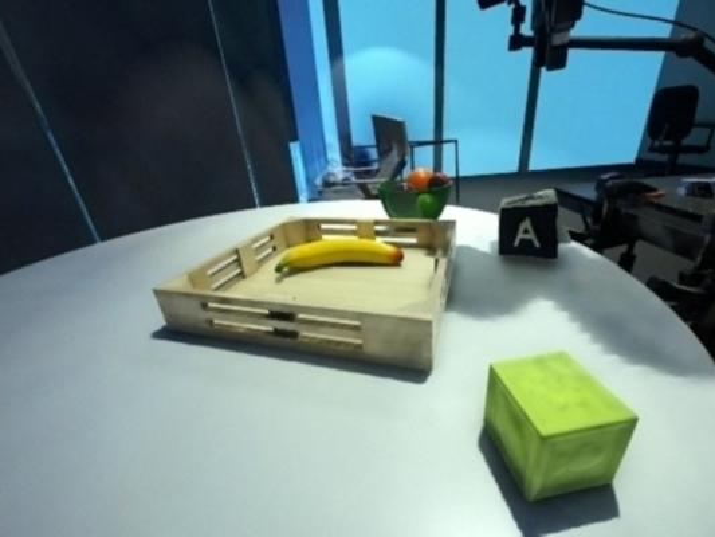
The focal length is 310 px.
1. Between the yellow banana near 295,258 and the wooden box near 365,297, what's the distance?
13.4 cm
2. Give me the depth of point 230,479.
20.4 cm
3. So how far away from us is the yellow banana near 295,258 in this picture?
46.2 cm
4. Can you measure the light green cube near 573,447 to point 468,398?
8.7 cm
